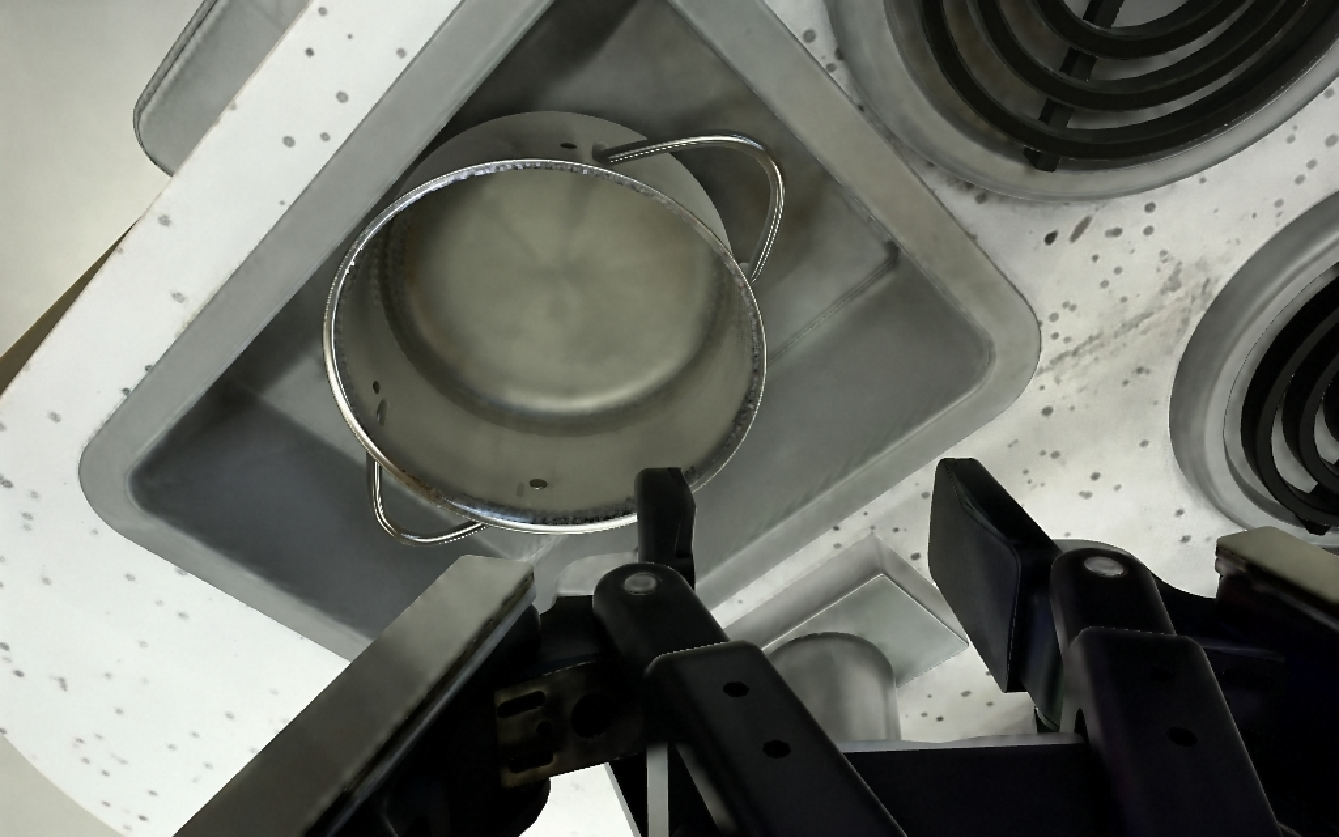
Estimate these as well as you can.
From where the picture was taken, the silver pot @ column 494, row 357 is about 35.9 centimetres away.
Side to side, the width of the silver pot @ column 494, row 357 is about 12.9 centimetres.
